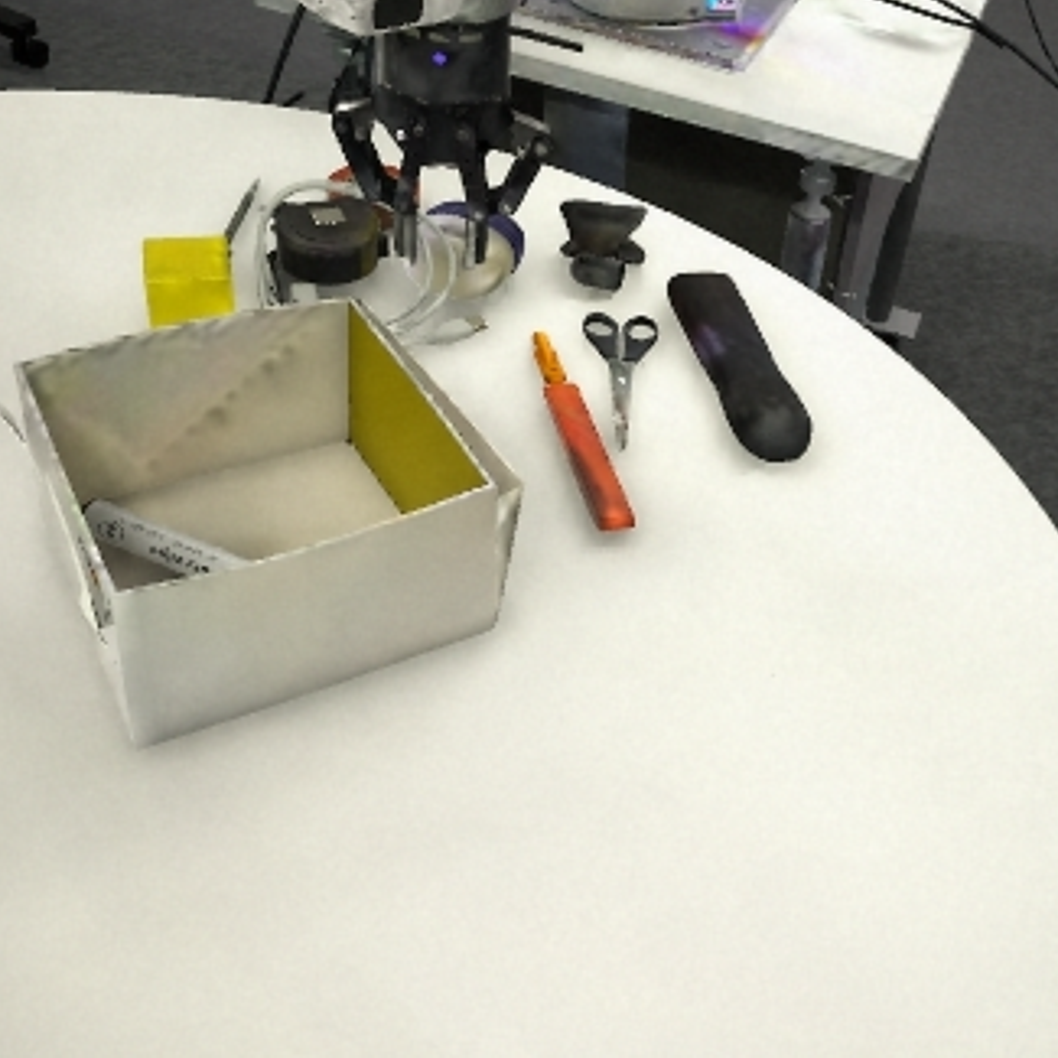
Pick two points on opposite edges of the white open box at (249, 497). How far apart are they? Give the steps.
Real span ~ 20.4 cm
Endpoints: (62, 563), (471, 420)
Apparent span = sqrt((471 - 62)**2 + (563 - 420)**2) = 433 px
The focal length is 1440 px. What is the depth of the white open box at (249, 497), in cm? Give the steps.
Distance from the camera = focal length * real span / apparent span = 1440 * 20.4 / 433 = 67.8 cm
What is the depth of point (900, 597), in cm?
81.0
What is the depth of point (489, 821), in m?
0.654
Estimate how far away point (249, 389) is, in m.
0.789
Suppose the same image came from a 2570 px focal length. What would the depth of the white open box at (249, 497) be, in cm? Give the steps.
Distance from the camera = focal length * real span / apparent span = 2570 * 20.4 / 433 = 121.1 cm
